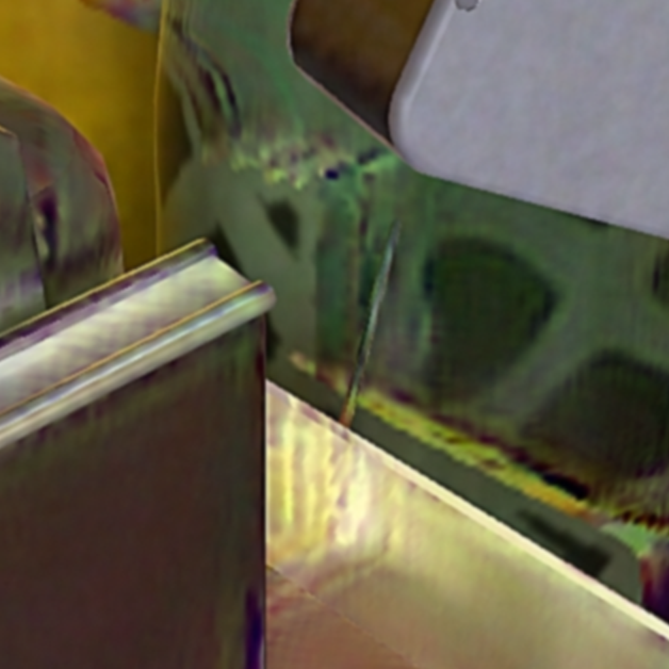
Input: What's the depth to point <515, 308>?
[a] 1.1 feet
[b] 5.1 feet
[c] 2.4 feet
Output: [b]
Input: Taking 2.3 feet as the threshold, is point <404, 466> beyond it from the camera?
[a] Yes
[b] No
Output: [a]
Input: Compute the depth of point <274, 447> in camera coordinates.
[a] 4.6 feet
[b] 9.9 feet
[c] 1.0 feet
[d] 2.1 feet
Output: [a]
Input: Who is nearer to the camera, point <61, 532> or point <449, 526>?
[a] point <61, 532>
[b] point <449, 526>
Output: [a]
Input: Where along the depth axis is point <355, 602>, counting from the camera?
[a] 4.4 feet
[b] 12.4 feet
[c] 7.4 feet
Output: [a]
